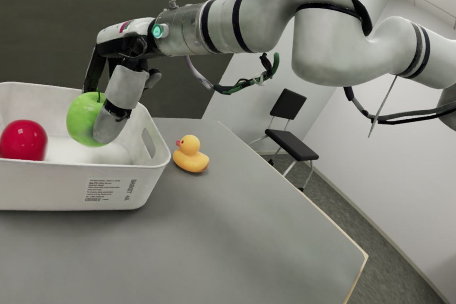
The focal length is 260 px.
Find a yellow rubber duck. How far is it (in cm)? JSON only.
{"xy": [197, 159], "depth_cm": 50.4}
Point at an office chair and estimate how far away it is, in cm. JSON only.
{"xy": [287, 95], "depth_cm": 208.9}
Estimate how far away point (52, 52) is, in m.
0.487
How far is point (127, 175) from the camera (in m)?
0.297
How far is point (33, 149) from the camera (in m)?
0.270
